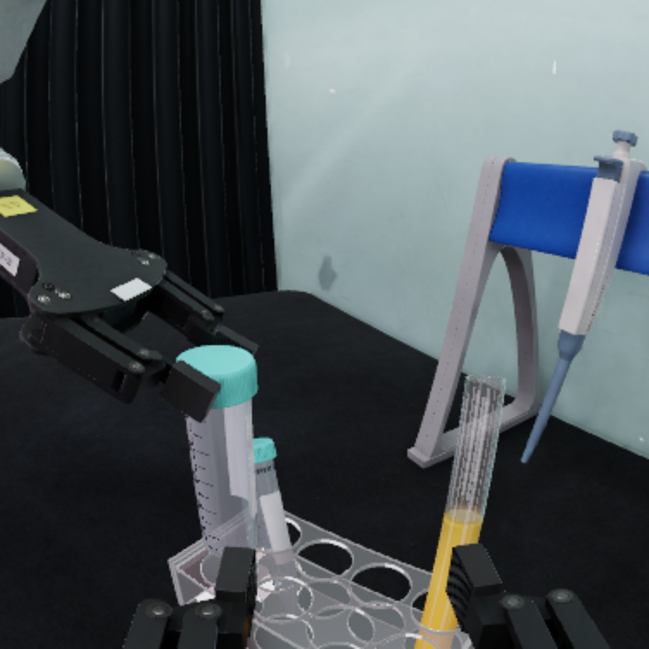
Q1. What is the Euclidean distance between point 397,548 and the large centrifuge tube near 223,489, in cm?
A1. roughly 20 cm

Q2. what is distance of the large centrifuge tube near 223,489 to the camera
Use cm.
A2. roughly 21 cm

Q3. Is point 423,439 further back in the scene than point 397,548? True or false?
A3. true

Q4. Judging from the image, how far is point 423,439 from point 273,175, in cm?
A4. roughly 74 cm

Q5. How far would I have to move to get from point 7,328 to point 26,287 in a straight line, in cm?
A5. roughly 65 cm

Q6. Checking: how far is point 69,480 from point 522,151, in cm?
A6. roughly 54 cm

